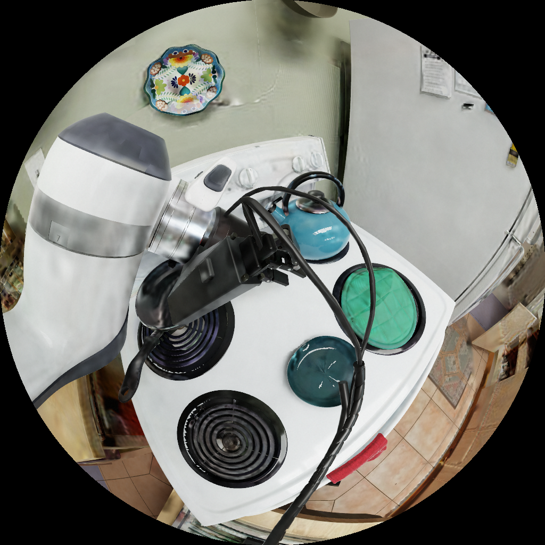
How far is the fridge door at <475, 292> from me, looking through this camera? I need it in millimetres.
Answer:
In this image, the depth of the fridge door at <475, 292> is roughly 392 mm.
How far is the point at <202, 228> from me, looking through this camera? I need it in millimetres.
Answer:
In this image, the depth of the point at <202, 228> is roughly 169 mm.
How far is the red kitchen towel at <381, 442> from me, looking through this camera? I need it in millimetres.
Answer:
In this image, the depth of the red kitchen towel at <381, 442> is roughly 215 mm.
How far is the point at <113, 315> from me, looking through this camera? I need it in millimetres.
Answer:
In this image, the depth of the point at <113, 315> is roughly 88 mm.
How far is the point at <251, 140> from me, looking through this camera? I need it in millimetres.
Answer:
In this image, the depth of the point at <251, 140> is roughly 499 mm.
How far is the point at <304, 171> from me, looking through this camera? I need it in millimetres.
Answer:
In this image, the depth of the point at <304, 171> is roughly 487 mm.
